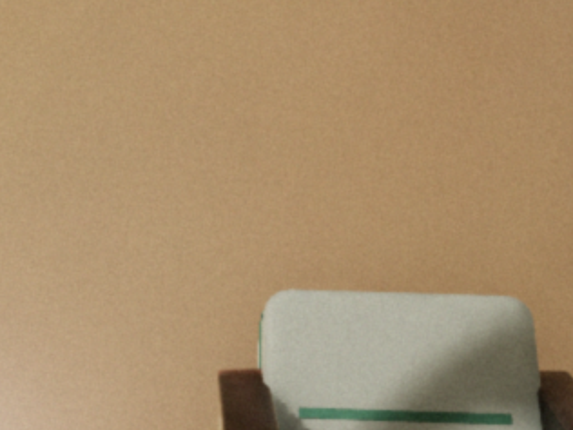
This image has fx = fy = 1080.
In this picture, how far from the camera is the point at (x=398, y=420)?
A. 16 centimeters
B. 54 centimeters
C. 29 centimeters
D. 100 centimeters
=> A
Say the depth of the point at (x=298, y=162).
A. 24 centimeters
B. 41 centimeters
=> A
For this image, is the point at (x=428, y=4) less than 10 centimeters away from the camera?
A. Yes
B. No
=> B
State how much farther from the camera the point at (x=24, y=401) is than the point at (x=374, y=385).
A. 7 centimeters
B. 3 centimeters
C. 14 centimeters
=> A
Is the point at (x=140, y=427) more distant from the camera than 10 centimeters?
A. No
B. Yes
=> B
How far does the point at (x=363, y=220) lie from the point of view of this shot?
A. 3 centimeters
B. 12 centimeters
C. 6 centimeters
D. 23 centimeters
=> D
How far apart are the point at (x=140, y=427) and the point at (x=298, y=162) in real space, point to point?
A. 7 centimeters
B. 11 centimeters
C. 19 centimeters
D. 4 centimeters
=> A
